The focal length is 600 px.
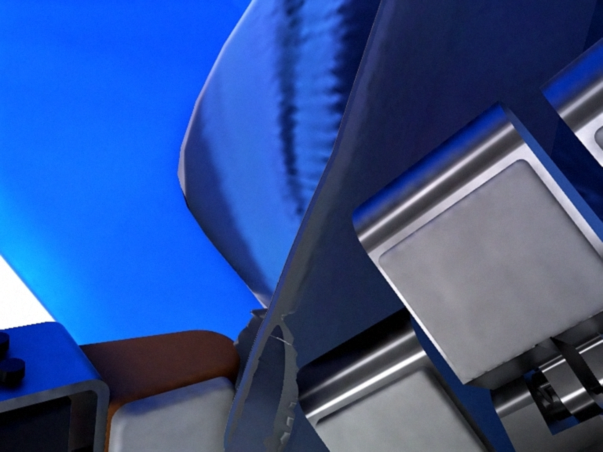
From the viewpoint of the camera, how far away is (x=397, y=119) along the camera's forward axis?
0.124 m

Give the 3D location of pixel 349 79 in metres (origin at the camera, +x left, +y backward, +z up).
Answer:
(-0.017, -0.213, 0.052)

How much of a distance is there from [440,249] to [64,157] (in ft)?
0.812

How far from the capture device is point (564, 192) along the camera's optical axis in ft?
0.265

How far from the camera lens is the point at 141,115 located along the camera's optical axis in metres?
0.310

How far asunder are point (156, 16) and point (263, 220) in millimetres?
159

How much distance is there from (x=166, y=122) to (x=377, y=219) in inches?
9.41

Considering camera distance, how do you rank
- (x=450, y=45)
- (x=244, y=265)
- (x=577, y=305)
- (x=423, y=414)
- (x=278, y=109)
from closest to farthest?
(x=577, y=305)
(x=423, y=414)
(x=450, y=45)
(x=278, y=109)
(x=244, y=265)

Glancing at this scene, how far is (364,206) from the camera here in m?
0.097

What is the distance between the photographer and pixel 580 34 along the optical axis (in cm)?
14.2

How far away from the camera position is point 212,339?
12.4 centimetres

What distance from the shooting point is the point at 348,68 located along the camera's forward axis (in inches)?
8.38

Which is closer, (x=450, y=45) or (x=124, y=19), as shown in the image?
(x=450, y=45)

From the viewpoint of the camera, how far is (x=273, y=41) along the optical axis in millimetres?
243

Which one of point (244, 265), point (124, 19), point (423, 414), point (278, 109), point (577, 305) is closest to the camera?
point (577, 305)

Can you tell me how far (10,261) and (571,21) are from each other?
0.785 ft

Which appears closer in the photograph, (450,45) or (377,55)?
(377,55)

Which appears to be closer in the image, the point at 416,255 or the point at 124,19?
the point at 416,255

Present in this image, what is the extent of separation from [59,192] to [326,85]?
0.143 m

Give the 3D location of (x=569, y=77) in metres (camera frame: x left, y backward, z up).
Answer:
(-0.034, -0.075, 0.019)

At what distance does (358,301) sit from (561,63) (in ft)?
0.242

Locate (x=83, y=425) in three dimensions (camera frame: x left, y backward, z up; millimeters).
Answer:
(38, -103, -35)

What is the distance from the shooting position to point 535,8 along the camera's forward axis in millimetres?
140
